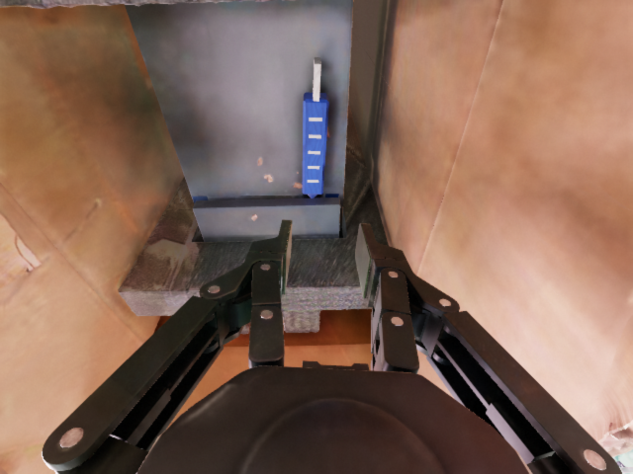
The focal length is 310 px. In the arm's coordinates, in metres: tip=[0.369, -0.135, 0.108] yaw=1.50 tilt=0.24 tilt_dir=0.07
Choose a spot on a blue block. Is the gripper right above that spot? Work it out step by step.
Blue block: at (313, 108)
Where the gripper would land: (319, 136)
Gap right in the picture: about -0.008 m
Gap up in the picture: about 0.024 m
Picture right, in the arm's axes = (cos(yaw), sin(yaw)) = (cos(1.50), sin(1.50)) = (0.071, 0.997)
Picture up, in the arm's axes = (-sin(yaw), cos(yaw)) = (-0.997, 0.071)
Move = gap right * picture right + gap up * picture up = -0.008 * (0.071, 0.997) + 0.024 * (-0.997, 0.071) = (-0.024, -0.006) m
New position = tip + move = (0.369, -0.135) + (-0.024, -0.006) = (0.345, -0.141) m
Length of the move = sqrt((-0.024)^2 + (-0.006)^2) = 0.025 m
Lined up (within 0.02 m)? 0.025 >= 0.02, so no
